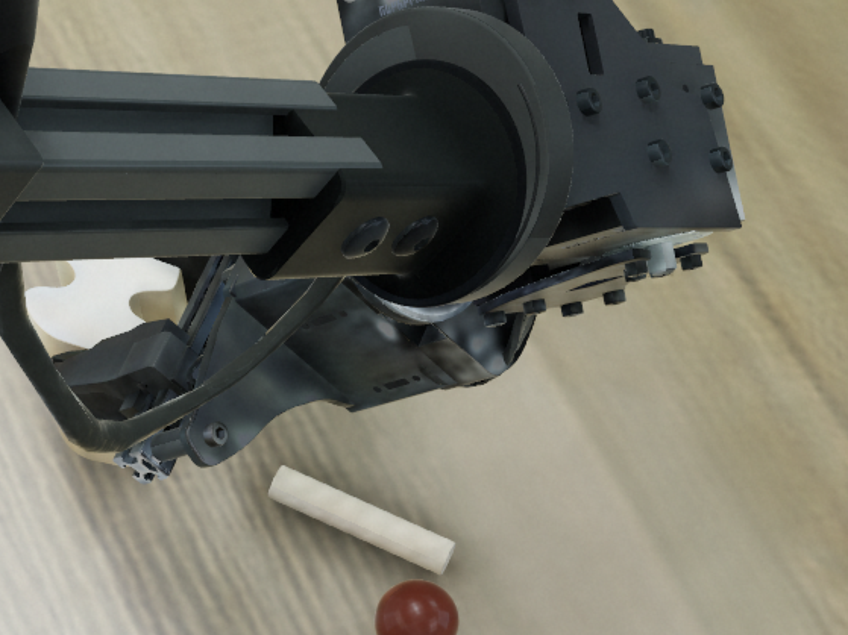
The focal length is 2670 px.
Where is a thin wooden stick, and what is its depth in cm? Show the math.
Location: (357, 513)
Endpoints: (273, 480), (448, 559)
Apparent size = √((448 - 273)² + (559 - 480)²) = 192 px
True size ≈ 4.8 cm
Distance = focal length × true size / apparent size = 2670 × 4.8 / 192 = 66.8 cm
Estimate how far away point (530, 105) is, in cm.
43.8
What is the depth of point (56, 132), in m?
0.37
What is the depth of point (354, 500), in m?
0.66
